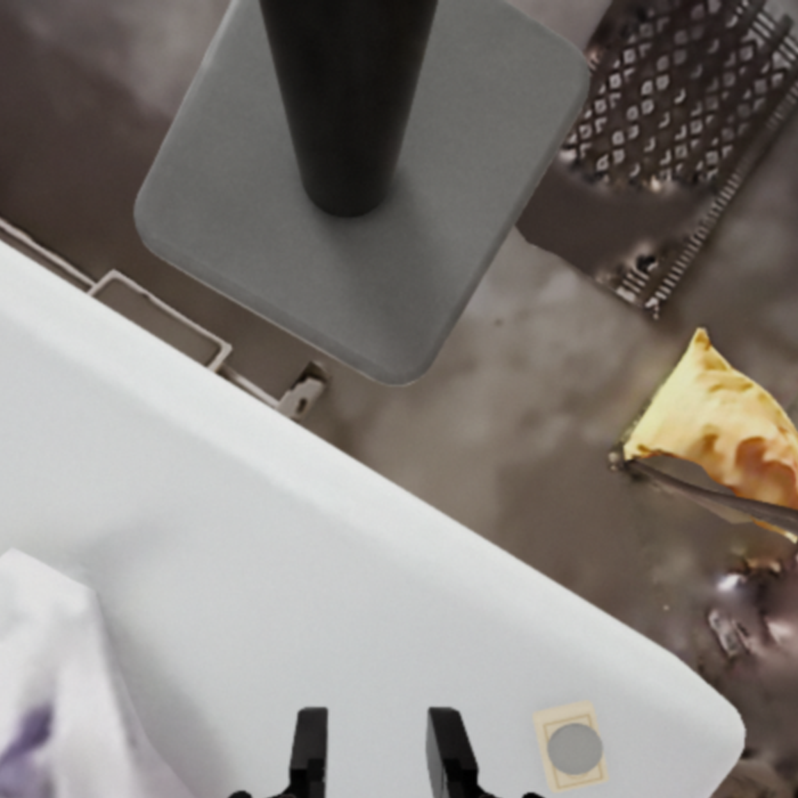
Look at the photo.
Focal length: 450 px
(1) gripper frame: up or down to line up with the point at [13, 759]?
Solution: down
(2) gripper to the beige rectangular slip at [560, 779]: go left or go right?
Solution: right
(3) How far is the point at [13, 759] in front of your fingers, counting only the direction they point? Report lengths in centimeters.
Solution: 3.4 cm
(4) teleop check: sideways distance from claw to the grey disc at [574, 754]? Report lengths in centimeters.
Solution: 8.8 cm right
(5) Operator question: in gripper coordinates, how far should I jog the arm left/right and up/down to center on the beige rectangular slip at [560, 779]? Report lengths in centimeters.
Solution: 8.4 cm right, then 7.9 cm down
